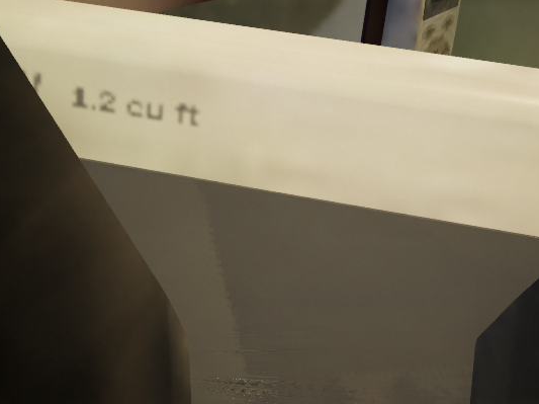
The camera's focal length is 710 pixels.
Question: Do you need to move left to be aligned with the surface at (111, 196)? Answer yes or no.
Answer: yes

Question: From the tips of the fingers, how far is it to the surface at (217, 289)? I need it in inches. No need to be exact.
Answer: 4 inches

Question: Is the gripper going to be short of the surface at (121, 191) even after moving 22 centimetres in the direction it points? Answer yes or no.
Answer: no

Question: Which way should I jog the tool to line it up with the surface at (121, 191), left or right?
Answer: left

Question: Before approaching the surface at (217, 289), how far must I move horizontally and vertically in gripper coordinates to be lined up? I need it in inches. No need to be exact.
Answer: left: 1 inch, down: 1 inch

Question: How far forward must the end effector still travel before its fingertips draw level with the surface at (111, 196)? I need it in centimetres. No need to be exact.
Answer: 9 centimetres

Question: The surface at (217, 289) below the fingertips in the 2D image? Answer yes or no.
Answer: no

